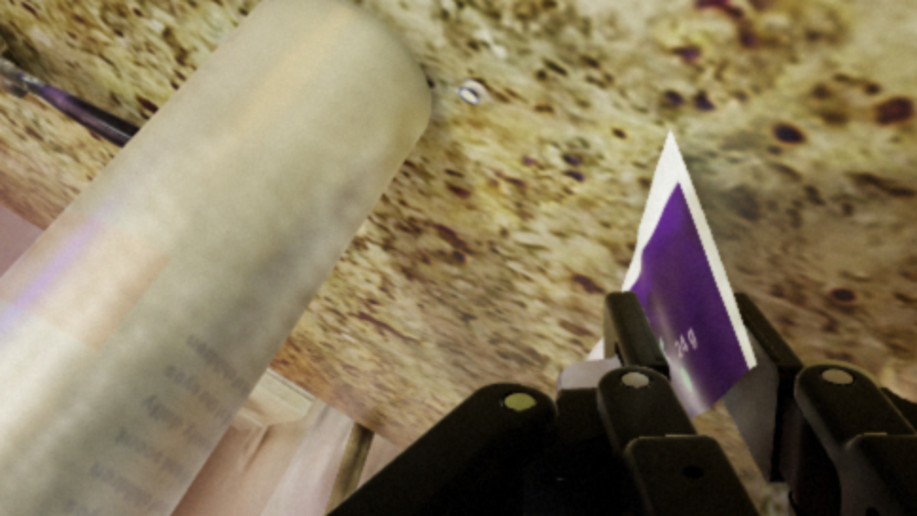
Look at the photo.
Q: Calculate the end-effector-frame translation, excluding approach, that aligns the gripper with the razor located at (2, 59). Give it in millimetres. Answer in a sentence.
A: 226 millimeters to the left and 50 millimeters up should do it.
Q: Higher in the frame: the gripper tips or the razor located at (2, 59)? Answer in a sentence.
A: In the frame, the razor located at (2, 59) appears higher than the gripper tips.
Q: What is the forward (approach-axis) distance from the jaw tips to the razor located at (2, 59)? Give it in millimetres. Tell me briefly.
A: Still 124 millimeters.
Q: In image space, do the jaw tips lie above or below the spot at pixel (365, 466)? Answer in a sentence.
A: In the photo, the jaw tips are above the spot at pixel (365, 466).
